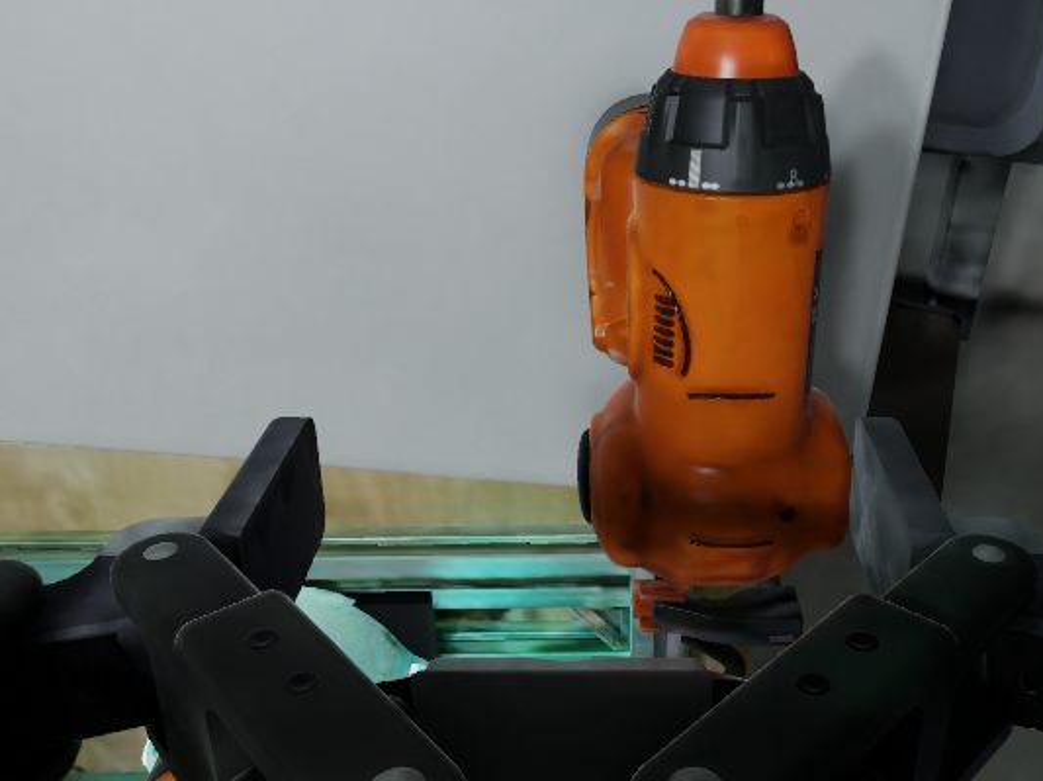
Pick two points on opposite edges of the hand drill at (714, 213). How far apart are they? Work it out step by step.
Actual span ≈ 14.8 cm
Endpoints: (714, 12), (714, 584)
Span in the image = 584 − 12 = 572 px
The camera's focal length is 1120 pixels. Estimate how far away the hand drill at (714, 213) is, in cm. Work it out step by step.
Depth = focal length × actual span ÷ span in the image = 1120 × 14.8 ÷ 572 = 29.0 cm
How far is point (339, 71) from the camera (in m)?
0.495
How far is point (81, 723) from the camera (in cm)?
13.5
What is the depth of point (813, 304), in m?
0.292
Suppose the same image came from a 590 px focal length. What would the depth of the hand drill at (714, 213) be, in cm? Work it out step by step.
Depth = focal length × actual span ÷ span in the image = 590 × 14.8 ÷ 572 = 15.3 cm
